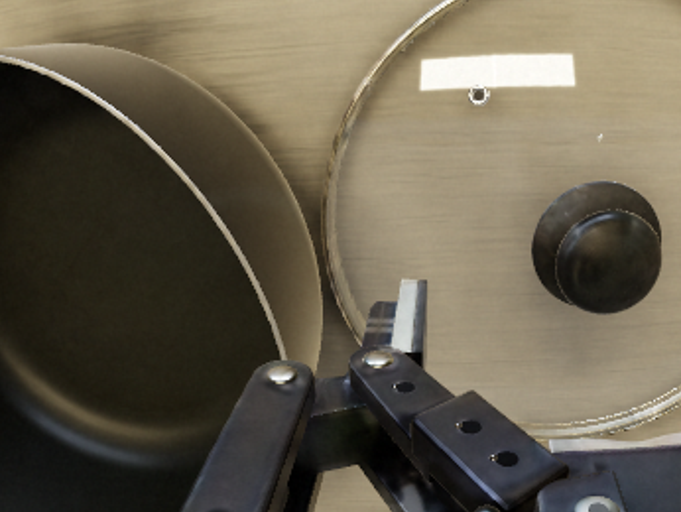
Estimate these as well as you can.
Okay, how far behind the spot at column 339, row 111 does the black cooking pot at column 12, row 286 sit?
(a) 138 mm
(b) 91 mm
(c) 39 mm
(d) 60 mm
(d) 60 mm

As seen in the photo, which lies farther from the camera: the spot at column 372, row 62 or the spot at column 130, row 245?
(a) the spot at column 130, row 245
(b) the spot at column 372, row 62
(a) the spot at column 130, row 245

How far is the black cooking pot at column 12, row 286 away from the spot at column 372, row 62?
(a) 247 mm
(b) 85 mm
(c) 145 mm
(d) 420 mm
(a) 247 mm

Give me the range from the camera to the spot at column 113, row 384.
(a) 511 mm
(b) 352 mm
(b) 352 mm

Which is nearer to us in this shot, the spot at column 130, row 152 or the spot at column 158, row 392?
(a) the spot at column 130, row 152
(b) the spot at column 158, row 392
(a) the spot at column 130, row 152

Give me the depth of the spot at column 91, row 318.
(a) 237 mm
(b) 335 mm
(b) 335 mm

